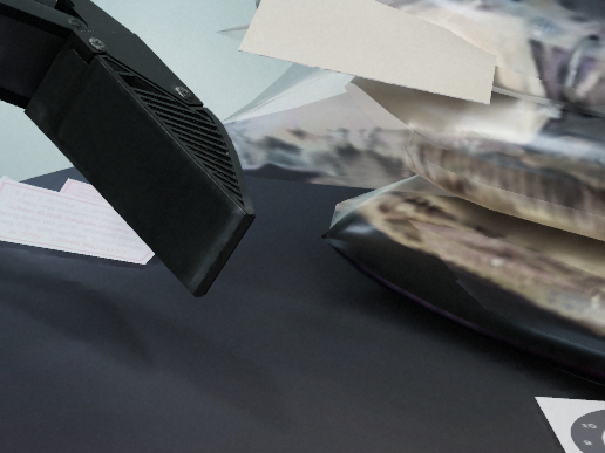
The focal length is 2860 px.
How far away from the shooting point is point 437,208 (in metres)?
0.78

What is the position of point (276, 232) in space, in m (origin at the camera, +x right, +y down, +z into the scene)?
(-0.008, 0.002, 0.814)

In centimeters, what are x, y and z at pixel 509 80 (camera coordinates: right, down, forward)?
(5.5, -3.9, 76.0)

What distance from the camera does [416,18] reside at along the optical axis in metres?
0.77

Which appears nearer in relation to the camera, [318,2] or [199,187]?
[199,187]

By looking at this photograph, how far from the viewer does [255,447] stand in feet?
2.20

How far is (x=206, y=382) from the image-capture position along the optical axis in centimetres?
70.1

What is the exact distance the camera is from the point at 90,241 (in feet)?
2.53

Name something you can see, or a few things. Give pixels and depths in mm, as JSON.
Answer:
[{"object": "paper label scraps", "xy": [51, 208], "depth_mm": 784}]

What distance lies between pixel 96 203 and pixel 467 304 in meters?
0.11

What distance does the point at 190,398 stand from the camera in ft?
2.26

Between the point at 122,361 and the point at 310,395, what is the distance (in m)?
0.05

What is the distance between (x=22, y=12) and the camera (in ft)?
2.34

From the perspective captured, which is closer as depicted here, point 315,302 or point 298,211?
point 315,302

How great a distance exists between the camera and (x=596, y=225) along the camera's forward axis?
2.413 feet

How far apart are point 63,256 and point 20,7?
0.264ft

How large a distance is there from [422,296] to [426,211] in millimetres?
28

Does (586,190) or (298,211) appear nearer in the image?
(586,190)
